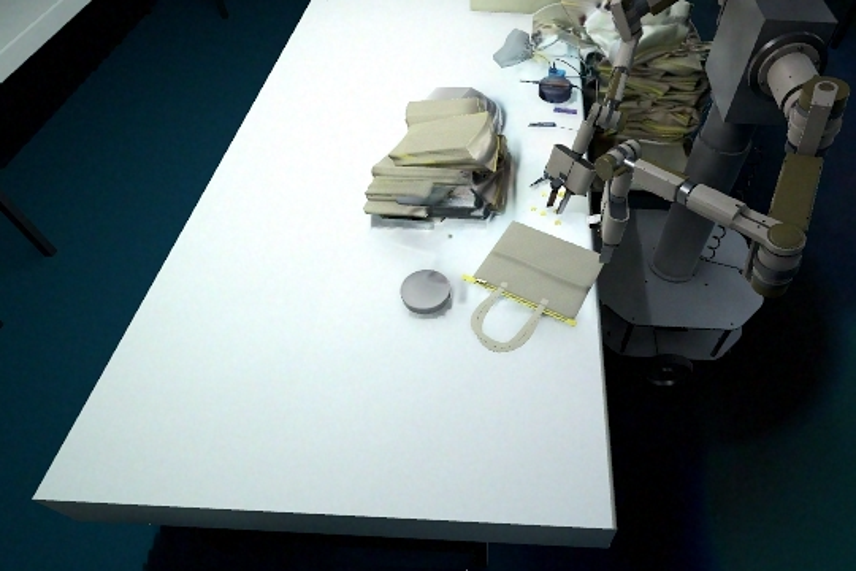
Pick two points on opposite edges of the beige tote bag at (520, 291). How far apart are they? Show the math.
Real size ~ 29.4 cm
Edge pixels: (477, 271), (575, 316)
Size in the image = sqrt((575 - 477)**2 + (316 - 271)**2) = 108 px
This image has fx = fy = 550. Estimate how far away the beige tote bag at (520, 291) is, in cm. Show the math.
Distance = focal length * real size / size in the image = 550 * 29.4 / 108 = 149.7 cm
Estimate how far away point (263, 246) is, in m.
1.532
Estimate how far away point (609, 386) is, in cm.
214.5
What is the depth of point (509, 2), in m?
2.374
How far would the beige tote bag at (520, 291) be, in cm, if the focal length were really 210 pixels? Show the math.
Distance = focal length * real size / size in the image = 210 * 29.4 / 108 = 57.2 cm
